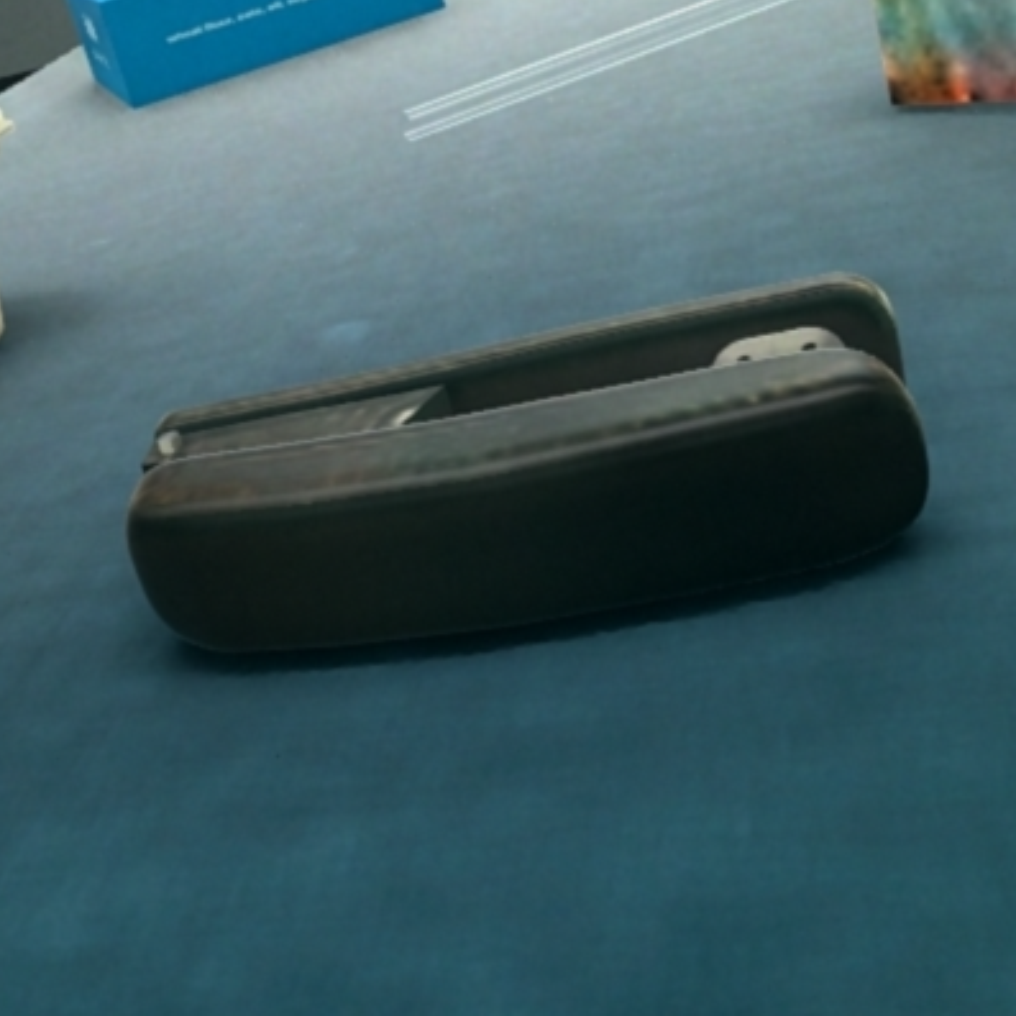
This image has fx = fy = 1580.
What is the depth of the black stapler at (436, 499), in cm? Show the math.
Real size ≈ 11.4 cm
Edges: (133, 563), (913, 400)
Size in pixels = √((913 - 133)² + (563 - 400)²) = 797 px
Distance = focal length × real size / size in pixels = 1580 × 11.4 / 797 = 22.6 cm
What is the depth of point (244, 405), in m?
0.259
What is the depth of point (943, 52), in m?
0.400
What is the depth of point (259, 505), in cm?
22.6
